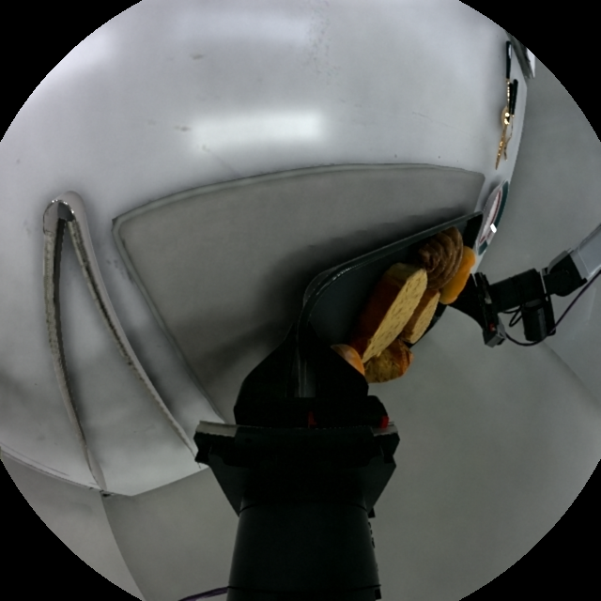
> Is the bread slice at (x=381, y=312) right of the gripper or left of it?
Right
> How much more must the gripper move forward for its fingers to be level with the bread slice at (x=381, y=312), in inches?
1.3 in
